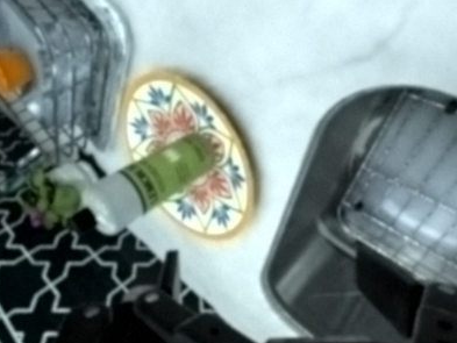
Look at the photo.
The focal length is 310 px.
Seen from the gripper's frame, the fingertips reach the sink grid rack at (451, 107) by moving 31.3 cm to the right, 8.6 cm up and 26.8 cm forward.
The straight-line distance between the gripper tips and the dish soap bottle at (142, 178) is 21.2 cm.
